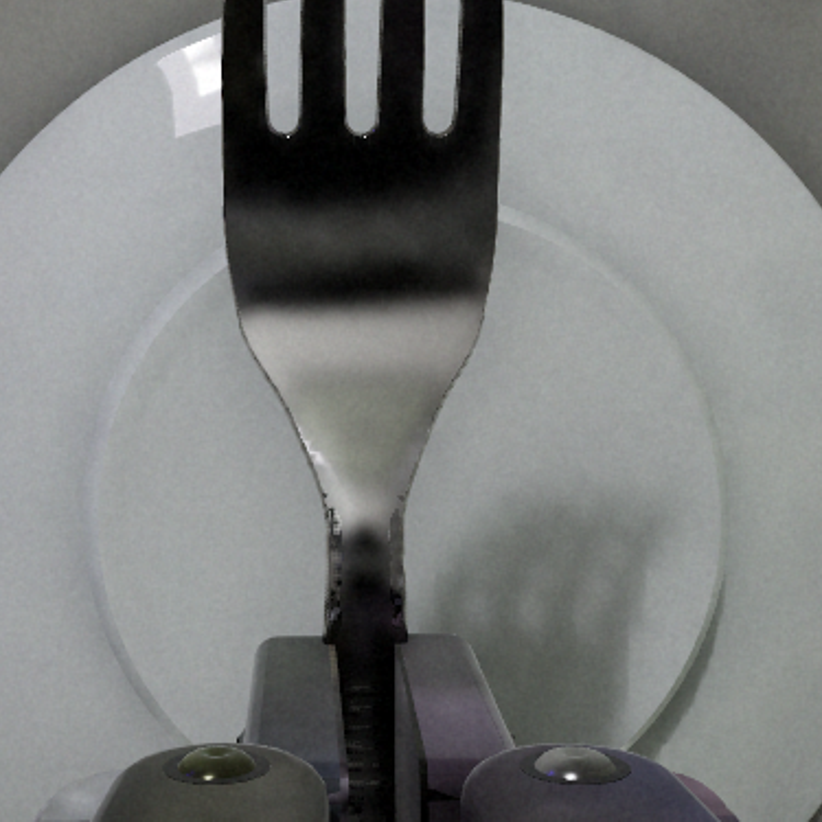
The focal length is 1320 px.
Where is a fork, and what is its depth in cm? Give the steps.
Pixel: (343, 218)
Edges: (248, 348), (475, 348)
Size in pixels = 475 − 248 = 227 px
Physical size ≈ 2.0 cm
Depth = focal length × physical size / size in pixels = 1320 × 2.0 / 227 = 11.6 cm
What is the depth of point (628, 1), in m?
0.18
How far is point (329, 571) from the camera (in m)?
0.11
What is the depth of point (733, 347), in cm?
17.1
